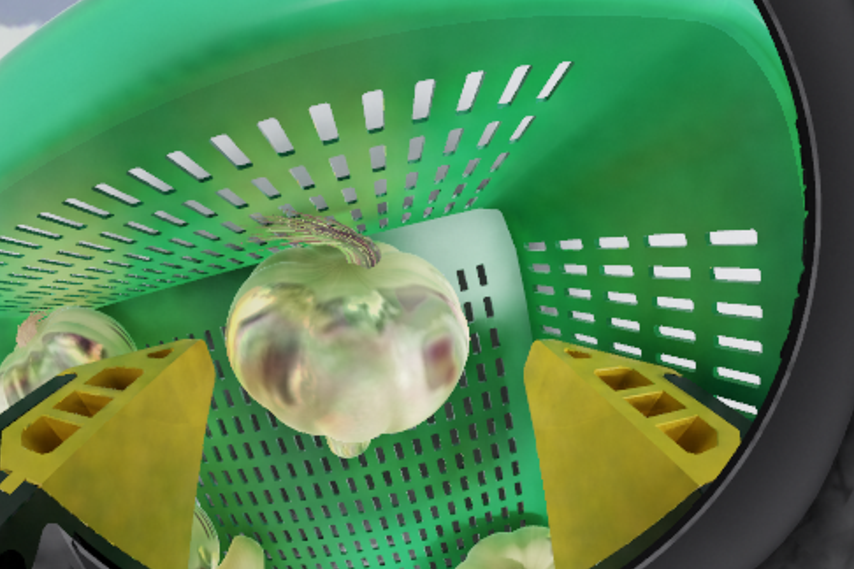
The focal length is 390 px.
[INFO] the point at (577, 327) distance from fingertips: 6.6cm.
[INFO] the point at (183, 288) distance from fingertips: 8.3cm.
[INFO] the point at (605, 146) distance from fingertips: 7.8cm.
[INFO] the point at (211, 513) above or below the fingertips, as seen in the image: Below.
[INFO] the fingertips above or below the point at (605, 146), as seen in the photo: Below.
